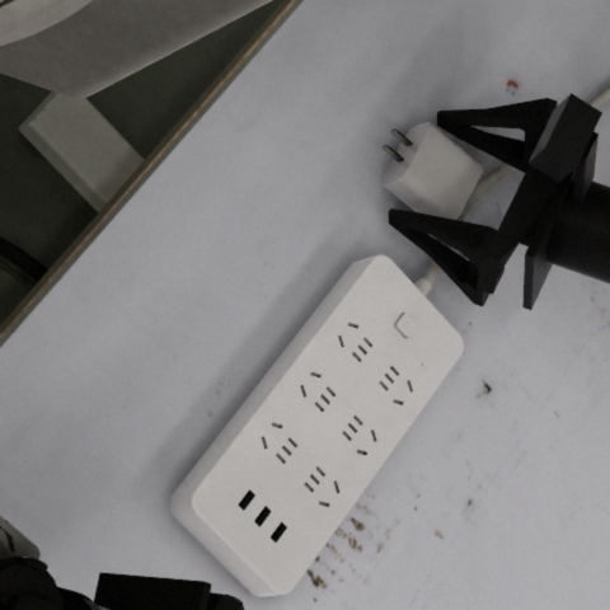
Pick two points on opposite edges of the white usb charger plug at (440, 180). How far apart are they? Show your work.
Actual span ≈ 5.6 cm
Opposite edges: (399, 147), (466, 202)
Apparent span = sqrt((466 - 399)^2 + (202 - 147)^2) = 87 px
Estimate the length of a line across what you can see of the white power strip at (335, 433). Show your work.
Actual span ≈ 8.9 cm
Opposite edges: (263, 378), (379, 467)
Apparent span = sqrt((379 - 263)^2 + (467 - 378)^2) = 146 px
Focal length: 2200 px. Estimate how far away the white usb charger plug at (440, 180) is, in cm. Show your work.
Depth = focal length * actual span / apparent span = 2200 * 5.6 / 87 = 141.6 cm
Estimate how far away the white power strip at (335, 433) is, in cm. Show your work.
Depth = focal length * actual span / apparent span = 2200 * 8.9 / 146 = 134.1 cm
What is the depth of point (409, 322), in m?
1.354
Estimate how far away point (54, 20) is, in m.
0.622
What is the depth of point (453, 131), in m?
1.413
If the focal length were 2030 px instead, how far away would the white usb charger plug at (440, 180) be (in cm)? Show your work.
Depth = focal length * actual span / apparent span = 2030 * 5.6 / 87 = 130.7 cm
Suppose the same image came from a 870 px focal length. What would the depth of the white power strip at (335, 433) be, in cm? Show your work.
Depth = focal length * actual span / apparent span = 870 * 8.9 / 146 = 53.0 cm
